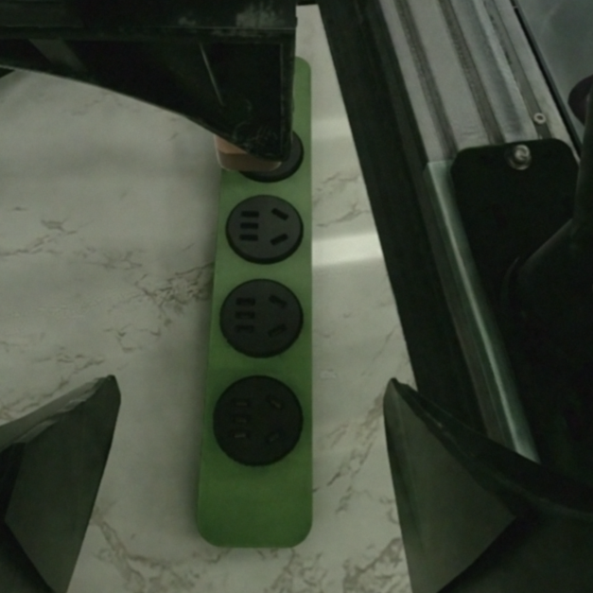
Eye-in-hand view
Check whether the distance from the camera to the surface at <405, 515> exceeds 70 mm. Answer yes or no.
Yes
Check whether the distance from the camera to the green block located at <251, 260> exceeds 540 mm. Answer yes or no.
No
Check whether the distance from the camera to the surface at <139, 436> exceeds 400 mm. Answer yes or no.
No
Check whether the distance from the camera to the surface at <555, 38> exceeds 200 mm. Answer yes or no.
Yes
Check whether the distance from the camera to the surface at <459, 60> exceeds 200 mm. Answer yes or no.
Yes
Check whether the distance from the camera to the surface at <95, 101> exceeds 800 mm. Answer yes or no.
No
